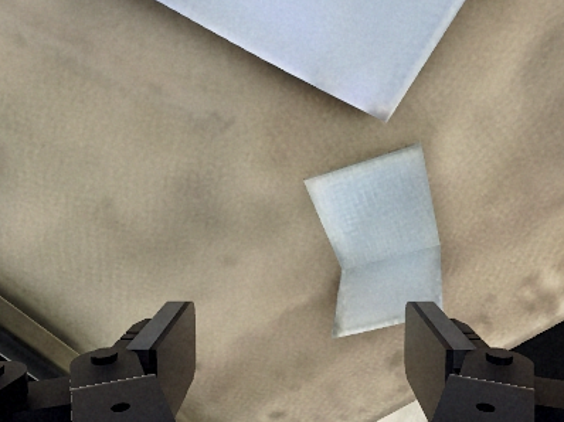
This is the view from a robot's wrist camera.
The small bent plate at 403,244 to pixel 345,94, how far in cm? A rough figure will do. Return JSON.
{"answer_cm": 6}

Pixel 82,368 to pixel 466,333, how far in cm? A rough figure will do. Return JSON.
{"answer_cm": 9}

Pixel 369,174 to pixel 427,36, how far in cm? A rough figure will do. Return JSON.
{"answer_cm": 5}

Pixel 543,391 to pixel 413,13, how far in cm? A rough figure will do. Return JSON.
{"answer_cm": 10}

Of pixel 345,94 and the small bent plate at 403,244, which is a longer way from the camera? Return JSON.
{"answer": "small bent plate at 403,244"}

Which of these is closer to the viewer: pixel 369,174 or pixel 427,36? Return JSON.
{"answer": "pixel 427,36"}

Estimate the camera's range to pixel 543,391. Measure in cm. A rough figure will do. Return JSON.
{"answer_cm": 9}

